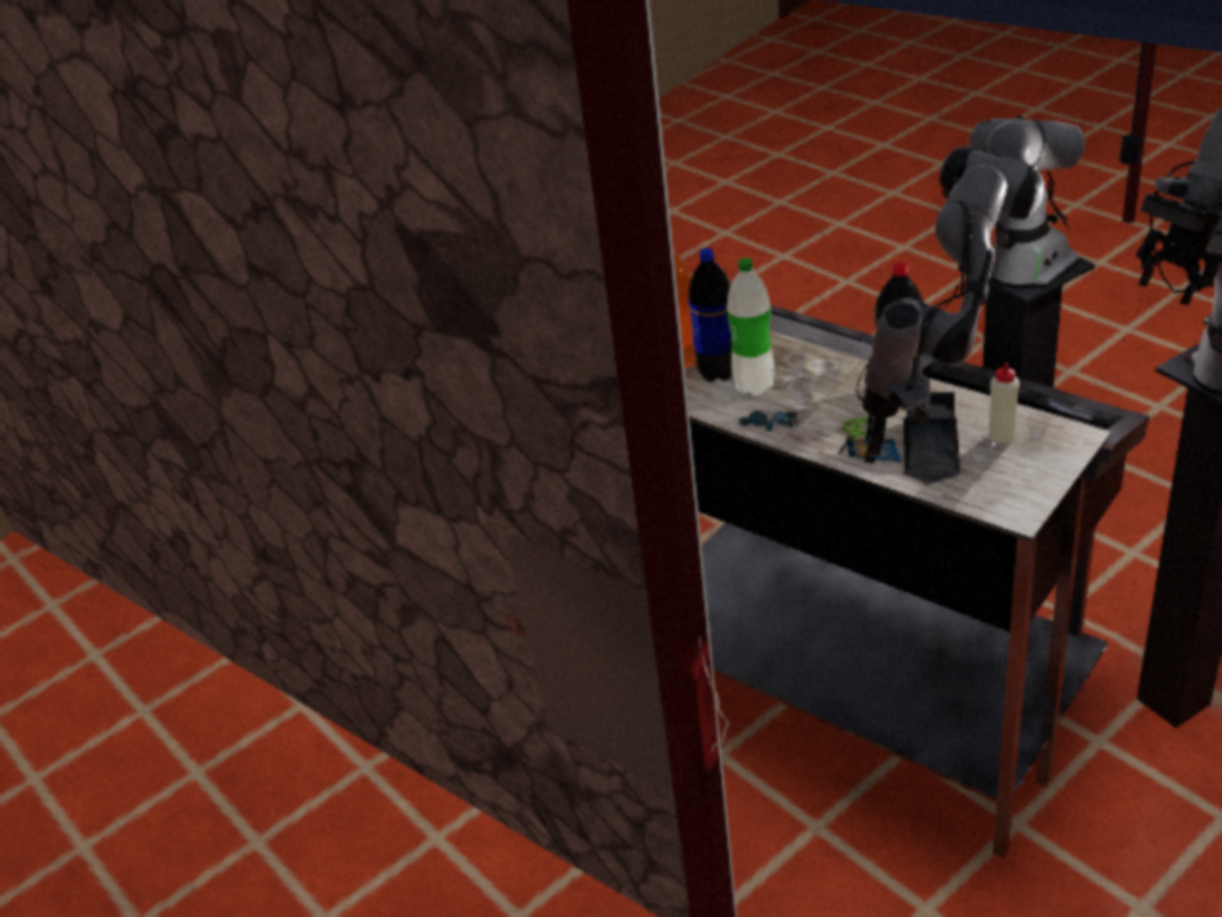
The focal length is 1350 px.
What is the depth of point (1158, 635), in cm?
341.6
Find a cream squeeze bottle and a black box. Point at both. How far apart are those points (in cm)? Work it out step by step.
Cream squeeze bottle: pixel (1001, 432), depth ≈ 282.3 cm
Black box: pixel (927, 457), depth ≈ 280.4 cm
Gap in the image plane ≈ 16.8 cm
Depth gap = 282.3 − 280.4 = 1.9 cm
Distance = √(gap in the image plane² + depth gap²) = √(16.8² + 1.9²) = 16.9 cm
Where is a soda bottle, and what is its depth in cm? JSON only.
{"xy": [751, 321], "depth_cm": 294.4}
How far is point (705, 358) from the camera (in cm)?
308.3
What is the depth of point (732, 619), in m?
3.772
